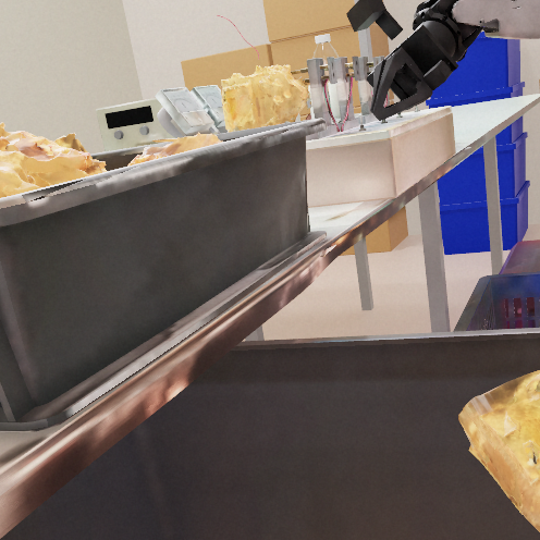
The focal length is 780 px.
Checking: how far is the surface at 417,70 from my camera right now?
Roughly 98.7cm

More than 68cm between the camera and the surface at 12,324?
No

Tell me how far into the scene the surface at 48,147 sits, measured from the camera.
Roughly 66.8cm

